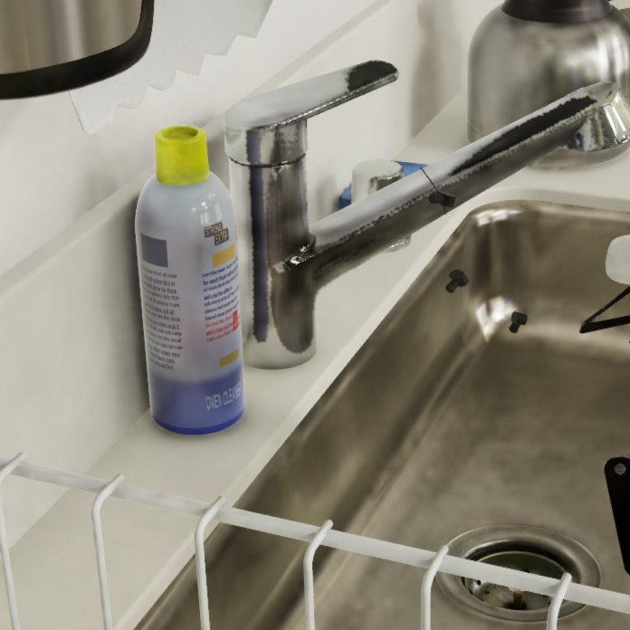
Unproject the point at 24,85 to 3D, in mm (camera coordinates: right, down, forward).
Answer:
(-96, -76, 487)

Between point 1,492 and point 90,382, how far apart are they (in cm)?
10.5

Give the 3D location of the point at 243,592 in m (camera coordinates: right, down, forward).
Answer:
(-0.045, 0.175, 0.925)

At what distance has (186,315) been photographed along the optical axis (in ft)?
3.019

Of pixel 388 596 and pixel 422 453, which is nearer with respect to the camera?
pixel 388 596

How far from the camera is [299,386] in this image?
1020mm

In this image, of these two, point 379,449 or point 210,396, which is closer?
point 210,396

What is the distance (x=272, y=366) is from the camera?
1040 mm

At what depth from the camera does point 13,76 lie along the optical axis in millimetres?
485

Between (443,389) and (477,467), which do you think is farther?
(443,389)

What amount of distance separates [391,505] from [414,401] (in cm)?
12.0

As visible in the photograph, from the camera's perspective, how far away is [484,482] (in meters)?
1.168

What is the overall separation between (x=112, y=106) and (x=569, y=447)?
0.709 meters

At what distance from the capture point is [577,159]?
53.71 inches

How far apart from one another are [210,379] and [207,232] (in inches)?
4.00

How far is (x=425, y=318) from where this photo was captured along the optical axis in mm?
1223

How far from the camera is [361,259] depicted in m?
1.035
